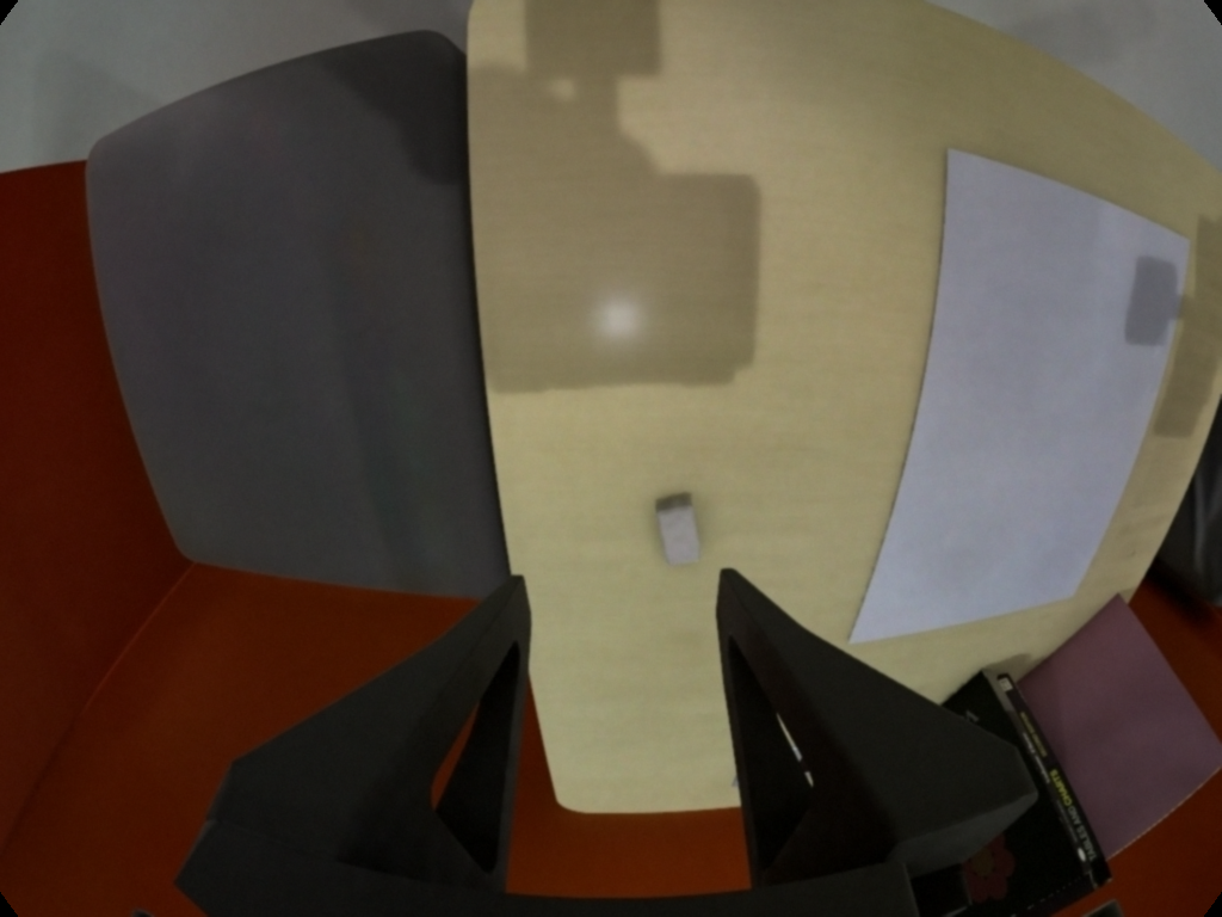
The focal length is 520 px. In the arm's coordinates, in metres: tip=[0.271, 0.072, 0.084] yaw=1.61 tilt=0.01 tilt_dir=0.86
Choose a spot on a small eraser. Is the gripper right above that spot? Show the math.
Small eraser: pixel (679, 519)
Going straight down, the gripper lands at: (617, 399)
Gap right in the picture ≈ 0.026 m
Gap up in the picture ≈ -0.055 m
Picture right, in the arm's axes = (cos(yaw), sin(yaw)) = (cos(1.61), sin(1.61)) = (-0.039, 0.999)
Picture up, in the arm's axes = (-sin(yaw), cos(yaw)) = (-0.999, -0.039)
Move = gap right · picture right + gap up · picture up = 0.026 · (-0.039, 0.999) + (-0.055) · (-0.999, -0.039) = (0.054, 0.028) m
Target = tip + move = (0.271, 0.072) + (0.054, 0.028) = (0.325, 0.100) m
Distance to move = √(0.054² + 0.028²) = 0.061 m
Lined up (within 0.02 m)? 0.061 ≥ 0.02, so no
